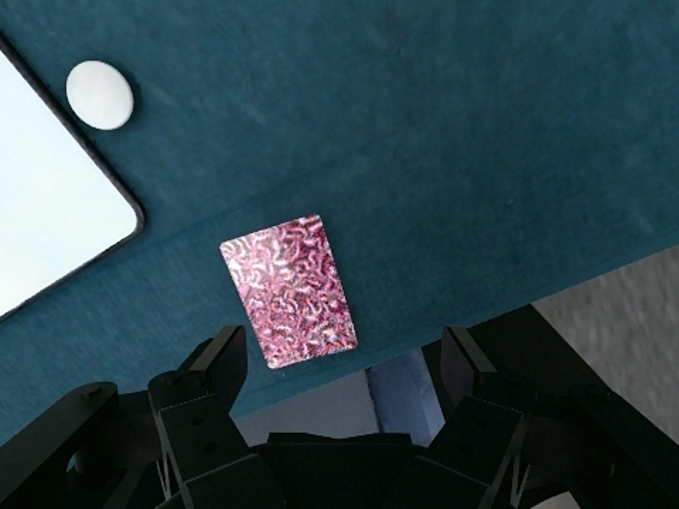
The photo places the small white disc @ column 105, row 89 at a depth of 0.181m.
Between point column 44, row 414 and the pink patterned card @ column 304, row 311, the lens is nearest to point column 44, row 414.
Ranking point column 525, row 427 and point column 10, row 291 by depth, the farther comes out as point column 10, row 291.
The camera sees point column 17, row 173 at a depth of 0.202m.
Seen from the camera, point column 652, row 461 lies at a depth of 0.075m.
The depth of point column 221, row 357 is 0.122m.
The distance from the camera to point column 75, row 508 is 0.089m.
